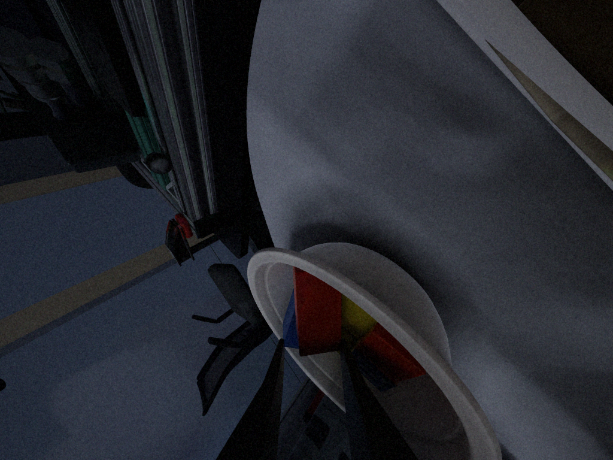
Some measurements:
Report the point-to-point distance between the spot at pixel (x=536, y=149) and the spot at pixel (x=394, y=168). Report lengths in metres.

0.046 m

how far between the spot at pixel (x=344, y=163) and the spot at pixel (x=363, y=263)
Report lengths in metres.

0.060 m

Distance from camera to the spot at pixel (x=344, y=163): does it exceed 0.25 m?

no

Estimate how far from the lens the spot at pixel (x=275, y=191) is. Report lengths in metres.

0.170 m

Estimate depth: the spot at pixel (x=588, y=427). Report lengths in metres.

0.093 m

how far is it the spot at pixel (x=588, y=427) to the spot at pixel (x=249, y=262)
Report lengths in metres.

0.198 m

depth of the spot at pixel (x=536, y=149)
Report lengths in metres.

0.063 m

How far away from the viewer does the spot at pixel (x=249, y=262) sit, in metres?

0.126 m

